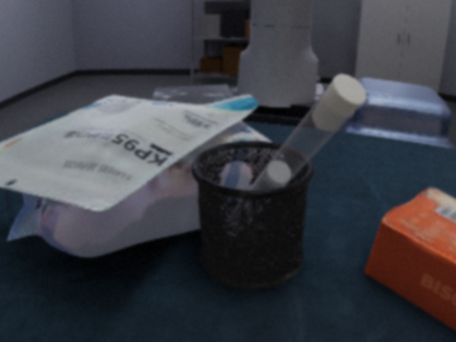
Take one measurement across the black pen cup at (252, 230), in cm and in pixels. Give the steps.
Physical size ≈ 12.0 cm
Edge pixels: (252, 141), (252, 289)
Apparent size = 289 - 141 = 148 px
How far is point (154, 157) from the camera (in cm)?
25.6
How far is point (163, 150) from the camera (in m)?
0.266
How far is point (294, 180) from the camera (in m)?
0.308
